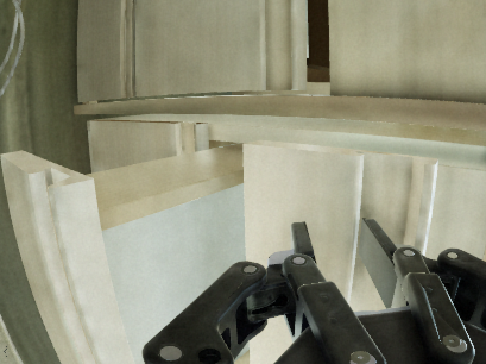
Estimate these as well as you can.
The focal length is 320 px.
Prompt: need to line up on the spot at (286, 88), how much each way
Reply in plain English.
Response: 1.7 centimeters left and 7.6 centimeters up in the gripper's own frame.

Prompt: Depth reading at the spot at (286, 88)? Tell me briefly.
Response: Around 29.5 centimeters.

